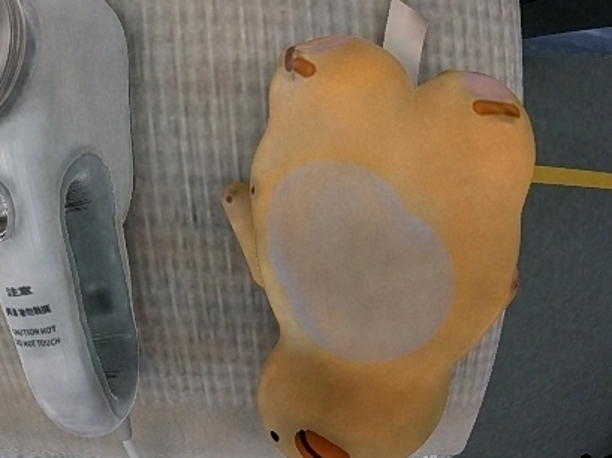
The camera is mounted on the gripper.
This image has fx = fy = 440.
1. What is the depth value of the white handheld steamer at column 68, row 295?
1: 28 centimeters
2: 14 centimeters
2: 14 centimeters
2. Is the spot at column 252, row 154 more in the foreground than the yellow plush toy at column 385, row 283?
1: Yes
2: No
2: No
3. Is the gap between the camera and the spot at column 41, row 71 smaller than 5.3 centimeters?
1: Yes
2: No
2: No
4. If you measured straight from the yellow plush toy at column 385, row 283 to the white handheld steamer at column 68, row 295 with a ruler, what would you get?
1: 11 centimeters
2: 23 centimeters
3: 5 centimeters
1: 11 centimeters
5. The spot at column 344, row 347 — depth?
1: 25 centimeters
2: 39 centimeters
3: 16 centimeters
3: 16 centimeters
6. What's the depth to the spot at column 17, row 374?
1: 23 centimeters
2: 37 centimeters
1: 23 centimeters
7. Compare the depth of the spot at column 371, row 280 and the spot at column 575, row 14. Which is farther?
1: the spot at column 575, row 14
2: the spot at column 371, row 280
1: the spot at column 575, row 14
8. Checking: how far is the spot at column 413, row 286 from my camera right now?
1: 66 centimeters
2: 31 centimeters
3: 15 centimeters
3: 15 centimeters
